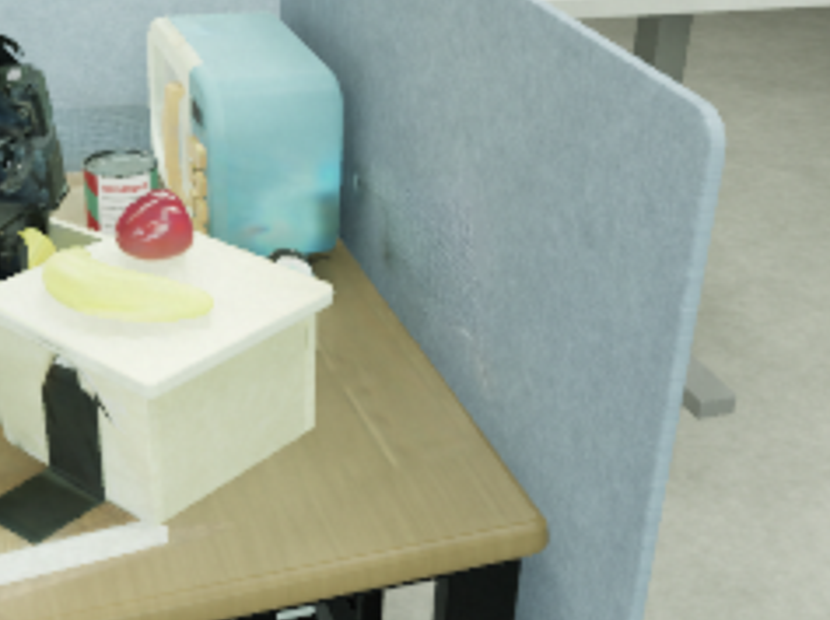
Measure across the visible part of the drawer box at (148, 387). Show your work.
Physical size ≈ 18.5 cm
Edges: (0, 392), (314, 382)
Size in the image = √((314 - 0)² + (392 - 382)²) = 314 px
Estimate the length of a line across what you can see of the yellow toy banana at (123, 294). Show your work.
Physical size ≈ 9.0 cm
Edges: (42, 267), (195, 318)
Size in the image = √((195 - 42)² + (318 - 267)²) = 161 px
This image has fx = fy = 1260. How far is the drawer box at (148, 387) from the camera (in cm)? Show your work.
Depth = focal length · physical size / size in the image = 1260 · 18.5 / 314 = 74.2 cm
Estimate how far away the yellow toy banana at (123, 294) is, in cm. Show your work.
Depth = focal length · physical size / size in the image = 1260 · 9.0 / 161 = 70.4 cm
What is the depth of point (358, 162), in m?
0.98
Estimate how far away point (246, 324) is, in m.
0.70
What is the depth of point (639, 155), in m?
0.58
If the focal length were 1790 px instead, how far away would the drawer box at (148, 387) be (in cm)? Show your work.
Depth = focal length · physical size / size in the image = 1790 · 18.5 / 314 = 105.5 cm
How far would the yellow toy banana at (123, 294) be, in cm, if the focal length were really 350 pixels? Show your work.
Depth = focal length · physical size / size in the image = 350 · 9.0 / 161 = 19.6 cm
